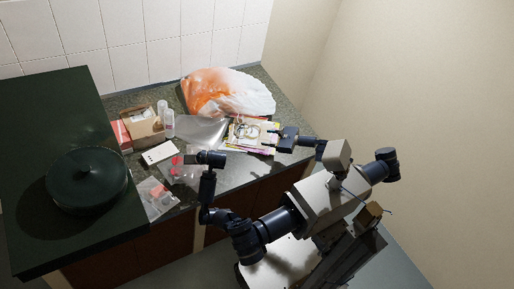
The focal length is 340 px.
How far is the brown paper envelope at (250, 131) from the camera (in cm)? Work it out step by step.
Physical size: about 22.4 cm
Edge pixels: (230, 128), (268, 135)
Size in the image = sqrt((268 - 230)^2 + (135 - 128)^2) = 39 px
Depth = focal length * physical size / size in the image = 340 * 22.4 / 39 = 195.3 cm
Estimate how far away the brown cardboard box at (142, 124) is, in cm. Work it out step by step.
Physical size: about 22.5 cm
Edge pixels: (136, 106), (150, 145)
Size in the image = sqrt((150 - 136)^2 + (145 - 106)^2) = 41 px
Depth = focal length * physical size / size in the image = 340 * 22.5 / 41 = 186.6 cm
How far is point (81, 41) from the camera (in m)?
1.698
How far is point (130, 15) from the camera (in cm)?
172.2
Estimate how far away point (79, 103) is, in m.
1.625
